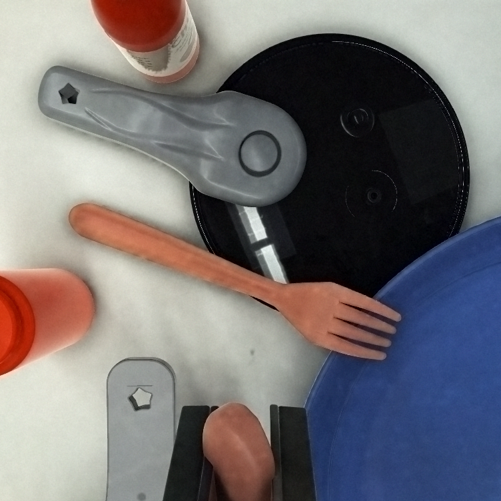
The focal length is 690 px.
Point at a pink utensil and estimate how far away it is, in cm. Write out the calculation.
Pixel: (321, 301)
Endpoints: (69, 212), (345, 321)
Size in pixels = √((345 − 69)² + (321 − 212)²) = 297 px
True size ≈ 12.8 cm
Depth = focal length × true size ÷ size in pixels = 690 × 12.8 ÷ 297 = 29.7 cm
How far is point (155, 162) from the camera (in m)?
0.30
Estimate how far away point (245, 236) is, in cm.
29.7
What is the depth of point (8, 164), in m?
0.30
